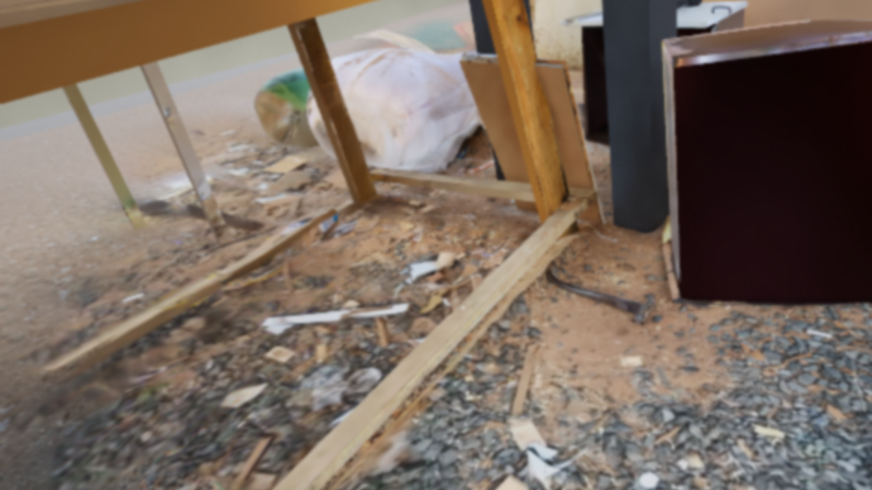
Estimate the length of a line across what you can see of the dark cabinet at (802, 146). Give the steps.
True size ≈ 62.5 cm
Opposite edges: (802, 21), (802, 301)
Size in the image = 301 − 21 = 280 px
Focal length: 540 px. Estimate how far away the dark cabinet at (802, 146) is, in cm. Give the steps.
Distance from the camera = focal length × true size ÷ size in the image = 540 × 62.5 ÷ 280 = 120.5 cm
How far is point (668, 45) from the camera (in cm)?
121.9
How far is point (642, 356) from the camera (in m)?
1.18
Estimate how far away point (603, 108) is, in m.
2.31
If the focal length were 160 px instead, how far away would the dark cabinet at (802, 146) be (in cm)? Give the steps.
Distance from the camera = focal length × true size ÷ size in the image = 160 × 62.5 ÷ 280 = 35.7 cm
